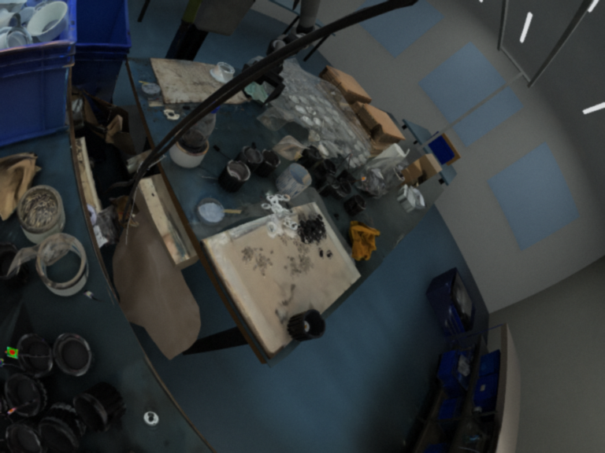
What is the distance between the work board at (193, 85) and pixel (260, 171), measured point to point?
38.0cm
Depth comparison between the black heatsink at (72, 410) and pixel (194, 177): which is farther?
pixel (194, 177)
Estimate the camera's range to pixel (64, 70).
26.6cm
